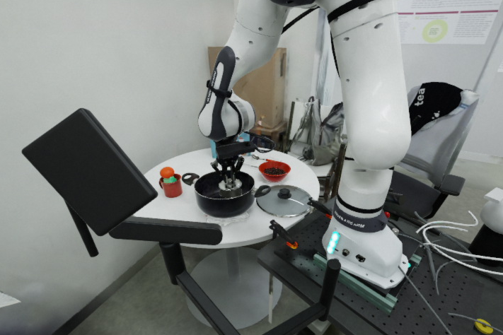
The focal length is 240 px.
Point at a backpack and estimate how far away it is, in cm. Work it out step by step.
Location: (327, 148)
Opposite edges: (308, 159), (333, 106)
Size in the image = √((333 − 308)² + (159 − 106)²) = 59 px
Real size ≈ 40.4 cm
Depth = focal length × real size / size in the image = 240 × 40.4 / 59 = 164.3 cm
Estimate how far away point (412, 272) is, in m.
0.64
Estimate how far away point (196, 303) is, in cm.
40.8
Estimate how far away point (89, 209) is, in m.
0.27
